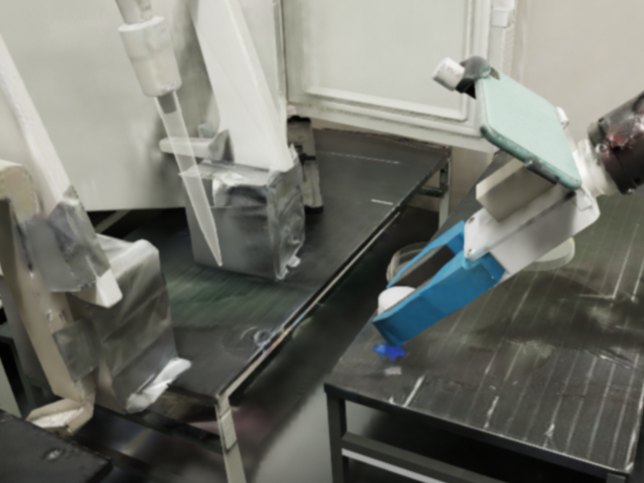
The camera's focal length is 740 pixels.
Question: Find the distance between the spot at [468, 223] and the camera.
Answer: 59.9 cm

Question: Who is nearer to the camera, the spot at [399, 83] or the spot at [130, 41]?
Answer: the spot at [130, 41]

Question: Tell me how much more distant the spot at [126, 167] is than the white pipette seen at [155, 40].
Answer: 25.2 cm

Question: How far is the spot at [74, 81] from where the picture was taken?
Answer: 78.1 cm

Question: I wonder if the spot at [138, 42] is further away from the camera than the spot at [113, 159]. Reply YES or NO.
Answer: NO

